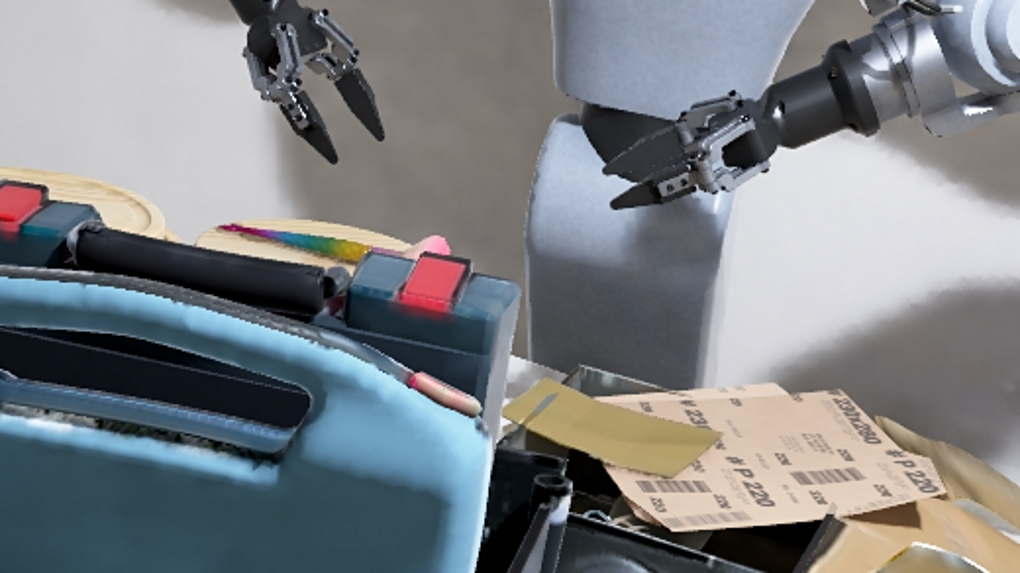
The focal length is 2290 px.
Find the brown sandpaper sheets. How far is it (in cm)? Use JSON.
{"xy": [740, 473], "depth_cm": 150.8}
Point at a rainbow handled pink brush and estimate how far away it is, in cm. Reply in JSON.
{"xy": [352, 250], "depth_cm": 182.5}
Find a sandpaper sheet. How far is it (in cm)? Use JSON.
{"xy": [701, 393], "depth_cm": 162.8}
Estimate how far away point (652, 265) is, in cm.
194.9
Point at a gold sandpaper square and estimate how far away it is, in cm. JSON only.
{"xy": [575, 409], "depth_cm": 157.0}
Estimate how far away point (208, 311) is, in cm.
104.0
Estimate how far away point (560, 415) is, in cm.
155.3
